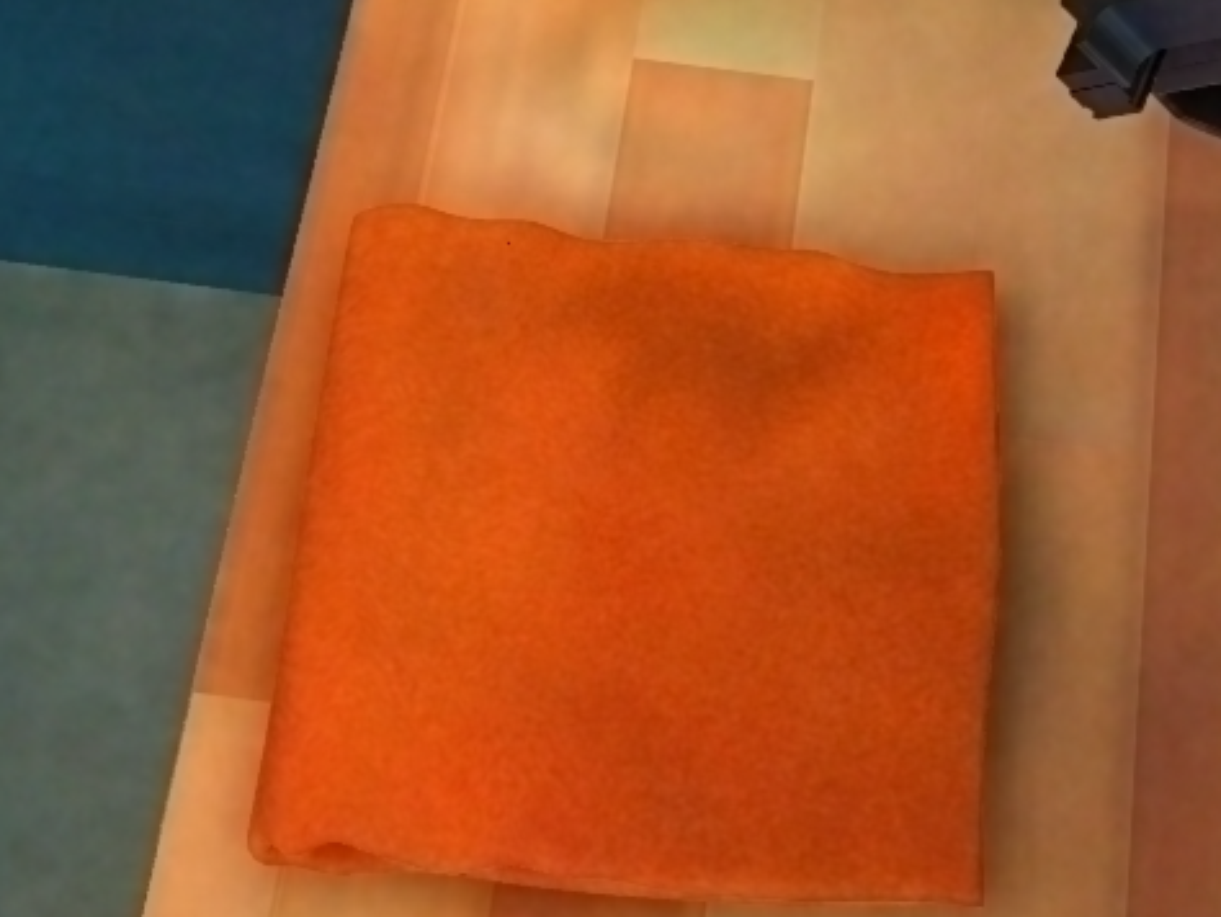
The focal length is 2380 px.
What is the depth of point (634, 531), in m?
0.360
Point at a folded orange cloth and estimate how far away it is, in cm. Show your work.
Location: (668, 663)
Edges: (296, 533), (999, 585)
Size in the image = √((999 - 296)² + (585 - 533)²) = 705 px
Actual size ≈ 10.6 cm
Distance = focal length · actual size / size in the image = 2380 · 10.6 / 705 = 35.8 cm
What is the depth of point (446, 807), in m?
0.341
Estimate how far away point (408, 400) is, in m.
0.365
